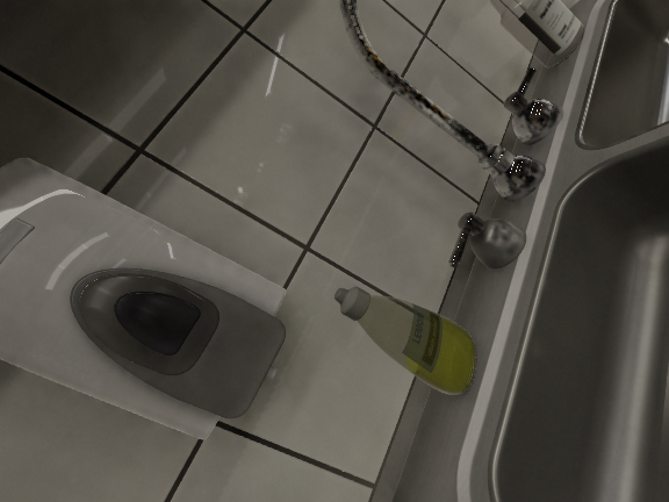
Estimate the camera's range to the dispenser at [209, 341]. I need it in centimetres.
22.0
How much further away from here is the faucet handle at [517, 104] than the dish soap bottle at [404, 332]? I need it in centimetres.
11.6
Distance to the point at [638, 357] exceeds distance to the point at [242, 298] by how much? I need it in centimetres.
4.6
